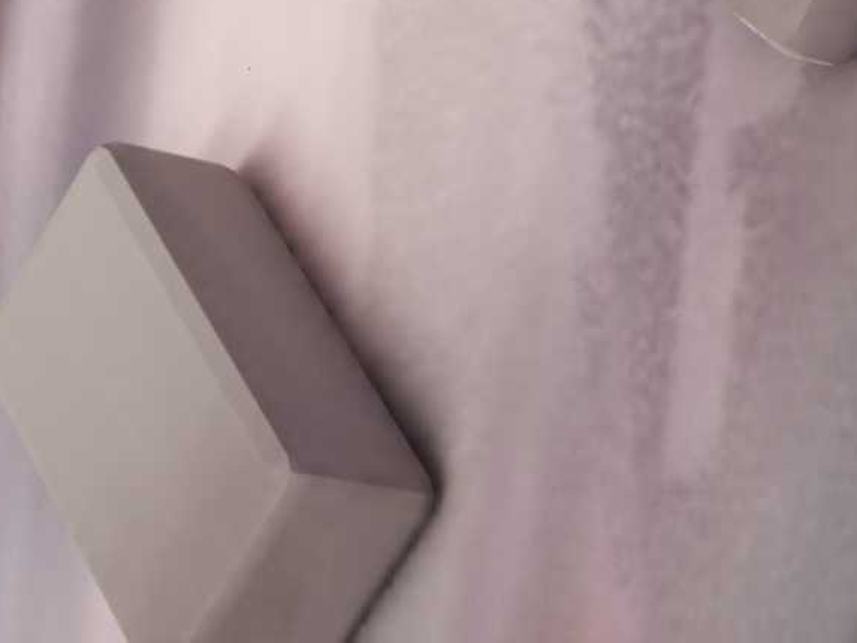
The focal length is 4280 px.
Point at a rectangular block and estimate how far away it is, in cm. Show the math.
Position in the image: (175, 370)
Edge pixels: (53, 498), (334, 324)
Size in the image = √((334 − 53)² + (498 − 324)²) = 331 px
True size ≈ 5.9 cm
Distance from the camera = focal length × true size ÷ size in the image = 4280 × 5.9 ÷ 331 = 76.3 cm
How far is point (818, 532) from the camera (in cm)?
65.1
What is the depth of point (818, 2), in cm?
64.9
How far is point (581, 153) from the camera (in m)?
0.71
